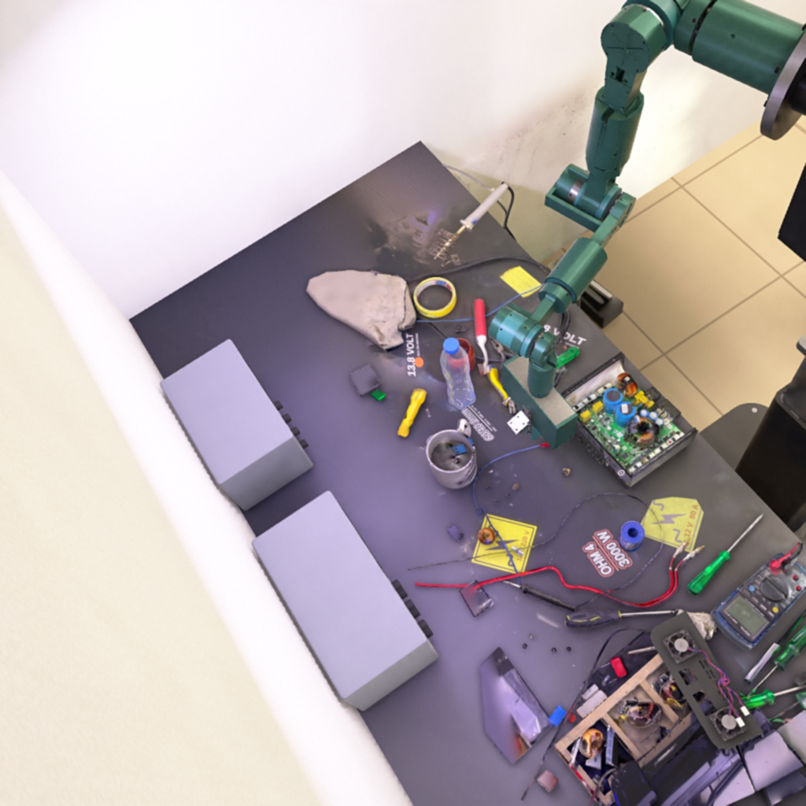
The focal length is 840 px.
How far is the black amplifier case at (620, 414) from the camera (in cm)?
152.8
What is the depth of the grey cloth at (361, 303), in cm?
184.3
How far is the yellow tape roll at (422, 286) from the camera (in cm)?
176.0
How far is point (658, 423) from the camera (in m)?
1.54
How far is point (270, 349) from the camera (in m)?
1.78
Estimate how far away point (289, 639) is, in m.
1.23
